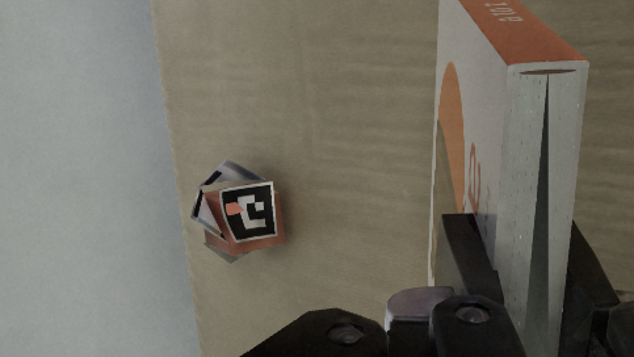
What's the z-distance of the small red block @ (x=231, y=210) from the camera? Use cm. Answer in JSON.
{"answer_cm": 40.5}
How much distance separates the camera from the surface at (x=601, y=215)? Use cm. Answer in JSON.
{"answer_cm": 25.8}
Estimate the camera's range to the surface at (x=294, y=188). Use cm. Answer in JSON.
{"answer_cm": 40.7}
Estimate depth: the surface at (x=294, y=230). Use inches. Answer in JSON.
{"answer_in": 16.3}
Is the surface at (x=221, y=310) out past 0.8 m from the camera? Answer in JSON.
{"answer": false}
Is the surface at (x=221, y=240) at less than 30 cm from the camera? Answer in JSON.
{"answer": false}
